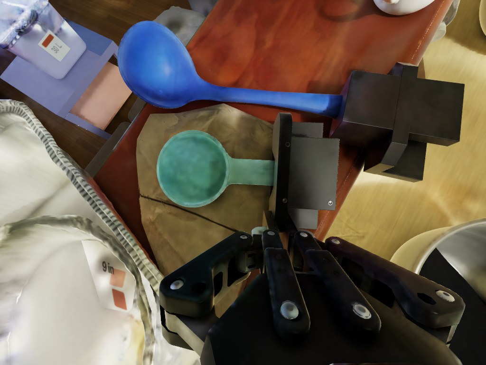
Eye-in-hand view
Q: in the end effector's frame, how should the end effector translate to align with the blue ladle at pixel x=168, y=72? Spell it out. twelve centimetres left, then fifteen centimetres up
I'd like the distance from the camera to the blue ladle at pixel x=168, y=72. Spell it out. twenty-two centimetres
